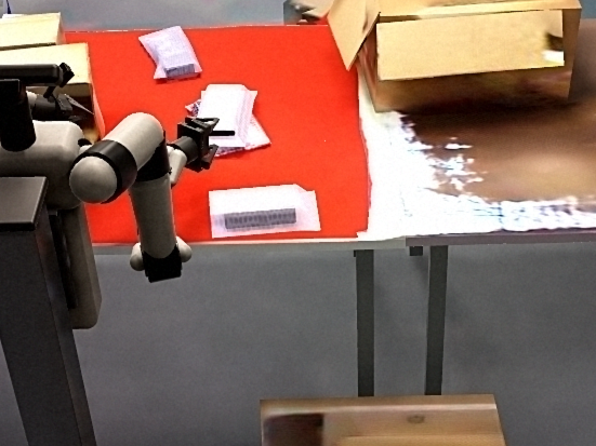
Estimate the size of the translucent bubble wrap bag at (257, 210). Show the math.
True size ~ 24.1 cm
Edges: (209, 214), (316, 206)
Size in pixels = sqrt((316 - 209)**2 + (214 - 206)**2) = 107 px
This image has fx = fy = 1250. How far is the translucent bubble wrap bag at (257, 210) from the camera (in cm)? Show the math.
Distance = focal length * true size / size in pixels = 1250 * 24.1 / 107 = 281.5 cm
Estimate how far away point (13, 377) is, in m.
2.22
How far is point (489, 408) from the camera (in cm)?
292.3
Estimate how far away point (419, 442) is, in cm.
284.8
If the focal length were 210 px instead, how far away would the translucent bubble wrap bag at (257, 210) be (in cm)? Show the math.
Distance = focal length * true size / size in pixels = 210 * 24.1 / 107 = 47.3 cm
